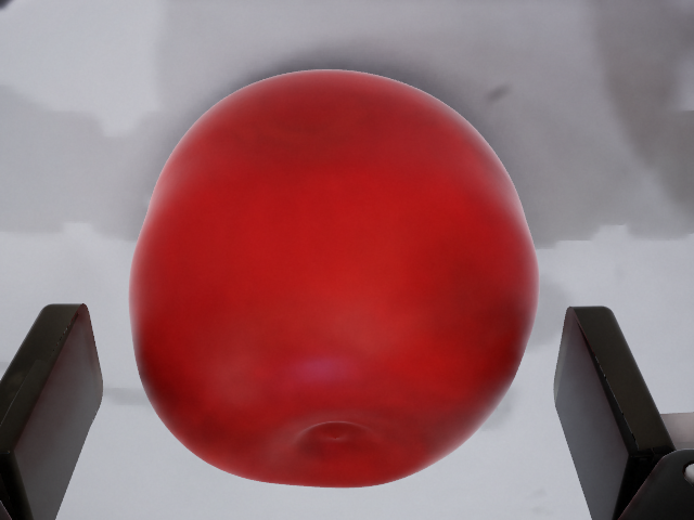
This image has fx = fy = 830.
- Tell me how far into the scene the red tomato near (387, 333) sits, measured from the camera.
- around 12.2 centimetres
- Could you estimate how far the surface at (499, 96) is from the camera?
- around 16.0 centimetres
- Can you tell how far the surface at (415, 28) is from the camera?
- around 14.9 centimetres
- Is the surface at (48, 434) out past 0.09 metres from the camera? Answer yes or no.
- yes
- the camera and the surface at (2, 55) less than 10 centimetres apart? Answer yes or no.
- no
